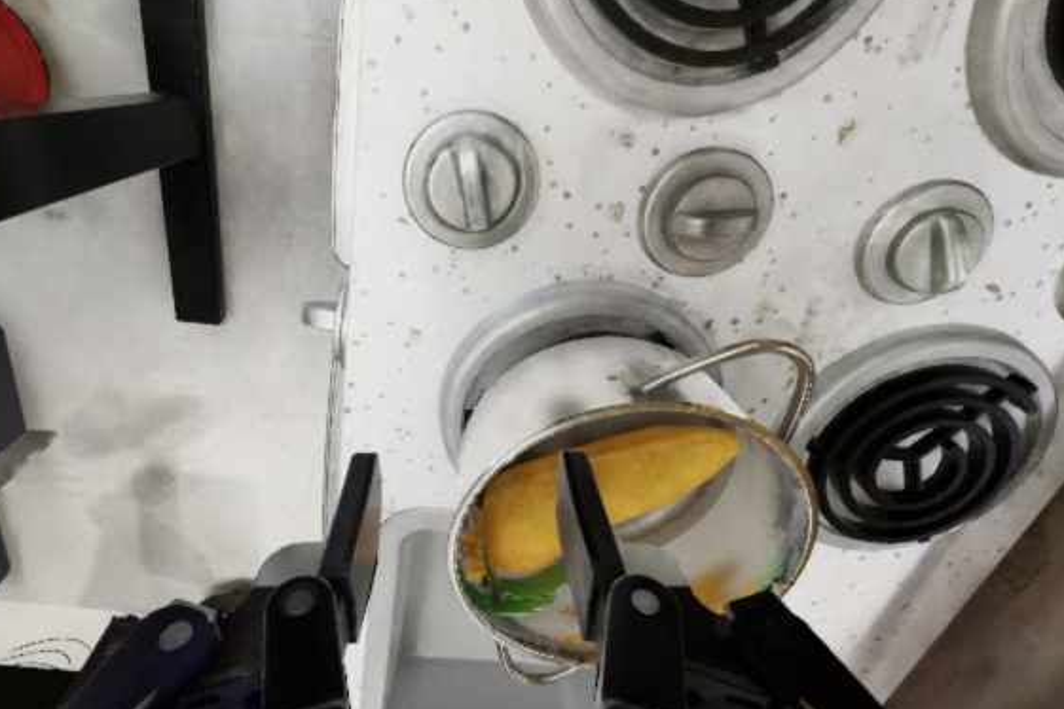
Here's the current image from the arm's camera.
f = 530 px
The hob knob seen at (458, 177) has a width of 3.3 cm.
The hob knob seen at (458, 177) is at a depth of 19.6 cm.
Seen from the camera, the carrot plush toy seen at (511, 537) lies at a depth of 20.8 cm.
